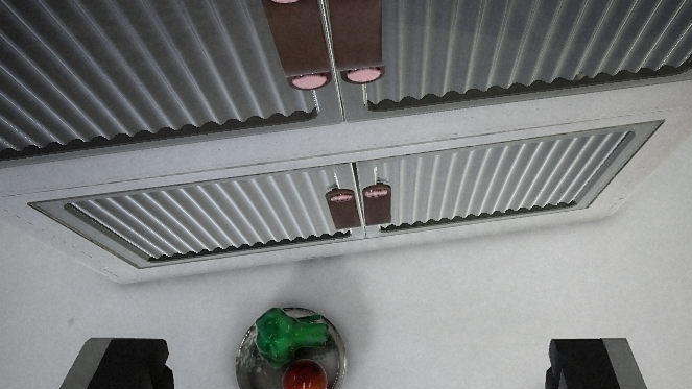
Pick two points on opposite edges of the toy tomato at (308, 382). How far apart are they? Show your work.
Physical size ≈ 3.6 cm
Endpoints: (283, 382), (326, 382)
Size in the image = 326 − 283 = 43 px
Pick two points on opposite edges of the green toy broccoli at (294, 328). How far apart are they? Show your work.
Physical size ≈ 5.9 cm
Endpoints: (256, 346), (321, 316)
Size in the image = √((321 − 256)² + (346 − 316)²) = 72 px
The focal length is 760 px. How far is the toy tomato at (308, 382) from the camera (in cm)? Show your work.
Depth = focal length × physical size ÷ size in the image = 760 × 3.6 ÷ 43 = 63.6 cm
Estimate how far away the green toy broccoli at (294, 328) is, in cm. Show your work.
Depth = focal length × physical size ÷ size in the image = 760 × 5.9 ÷ 72 = 62.3 cm
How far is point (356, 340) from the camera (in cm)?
68.0
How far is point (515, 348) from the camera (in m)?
0.678
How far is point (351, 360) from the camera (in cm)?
67.4
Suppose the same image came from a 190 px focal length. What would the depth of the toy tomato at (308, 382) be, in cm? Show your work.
Depth = focal length × physical size ÷ size in the image = 190 × 3.6 ÷ 43 = 15.9 cm
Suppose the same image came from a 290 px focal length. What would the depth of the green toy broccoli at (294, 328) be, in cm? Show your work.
Depth = focal length × physical size ÷ size in the image = 290 × 5.9 ÷ 72 = 23.8 cm
